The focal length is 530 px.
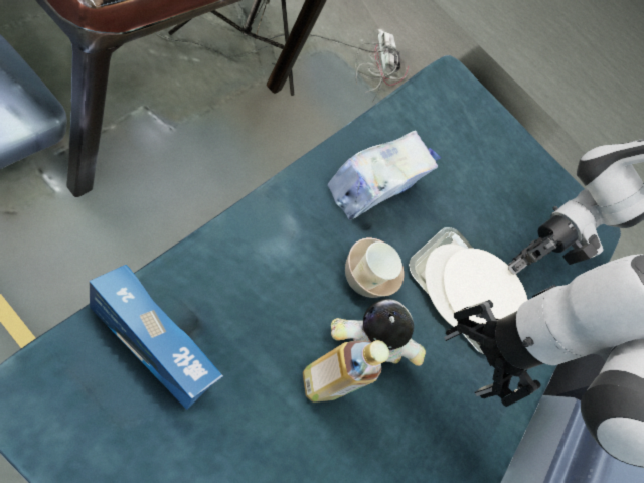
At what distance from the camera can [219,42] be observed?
7.272 ft

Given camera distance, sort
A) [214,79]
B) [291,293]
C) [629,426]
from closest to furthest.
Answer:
[629,426], [291,293], [214,79]

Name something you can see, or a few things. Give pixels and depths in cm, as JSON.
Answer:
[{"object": "yellow drink bottle", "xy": [317, 377], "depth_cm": 84.2}, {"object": "blue cookie box", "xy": [155, 331], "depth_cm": 73.5}, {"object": "paper cup", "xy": [380, 259], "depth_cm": 102.6}, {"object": "white plate", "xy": [438, 298], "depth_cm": 107.3}]

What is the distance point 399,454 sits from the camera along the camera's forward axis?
91.1cm

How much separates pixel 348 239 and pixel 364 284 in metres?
0.113

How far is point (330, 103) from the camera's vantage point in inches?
91.96

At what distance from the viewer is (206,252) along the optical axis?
92.8 centimetres

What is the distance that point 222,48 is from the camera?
2208 mm

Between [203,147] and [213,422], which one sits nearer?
[213,422]

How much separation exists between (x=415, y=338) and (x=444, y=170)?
0.465 m

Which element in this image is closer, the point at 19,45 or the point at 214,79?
the point at 19,45

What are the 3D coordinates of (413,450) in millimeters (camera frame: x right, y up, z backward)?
(160, -367, -924)

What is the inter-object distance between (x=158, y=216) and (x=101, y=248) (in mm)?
212

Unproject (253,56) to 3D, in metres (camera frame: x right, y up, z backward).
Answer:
(-0.296, 0.794, -2.262)

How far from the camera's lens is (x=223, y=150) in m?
1.976

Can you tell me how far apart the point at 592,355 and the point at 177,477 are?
1.064 meters

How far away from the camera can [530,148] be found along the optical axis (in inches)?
58.92

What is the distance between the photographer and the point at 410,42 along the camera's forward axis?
280.3 cm
